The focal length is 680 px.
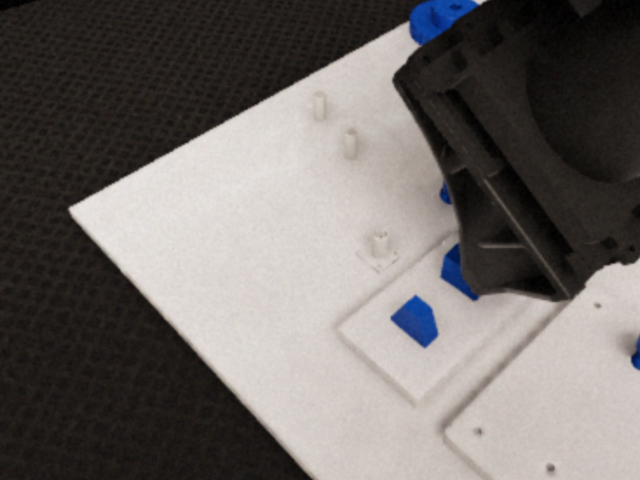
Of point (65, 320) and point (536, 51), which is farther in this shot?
point (65, 320)

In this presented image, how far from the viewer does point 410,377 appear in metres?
0.298

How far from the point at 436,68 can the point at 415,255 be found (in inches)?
6.01

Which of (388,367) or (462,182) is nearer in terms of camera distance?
(462,182)

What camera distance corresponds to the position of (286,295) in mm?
338

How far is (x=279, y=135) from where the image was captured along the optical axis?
1.365 feet

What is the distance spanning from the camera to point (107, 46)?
494 mm

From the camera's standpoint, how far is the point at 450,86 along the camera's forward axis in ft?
0.704

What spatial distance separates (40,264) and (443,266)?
0.684ft

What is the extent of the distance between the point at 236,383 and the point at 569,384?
5.68 inches

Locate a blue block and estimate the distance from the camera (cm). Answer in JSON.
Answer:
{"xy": [421, 316], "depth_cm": 29.8}

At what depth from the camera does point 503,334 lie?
0.322 m

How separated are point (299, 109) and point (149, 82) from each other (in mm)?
112

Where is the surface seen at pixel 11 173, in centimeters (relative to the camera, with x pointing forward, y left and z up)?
(40.7, 18.4, 4.0)

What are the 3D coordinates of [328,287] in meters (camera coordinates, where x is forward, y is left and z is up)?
(0.341, -0.005, -0.023)

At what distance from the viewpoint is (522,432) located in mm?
282

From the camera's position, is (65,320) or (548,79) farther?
(65,320)

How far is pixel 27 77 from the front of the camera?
1.541ft
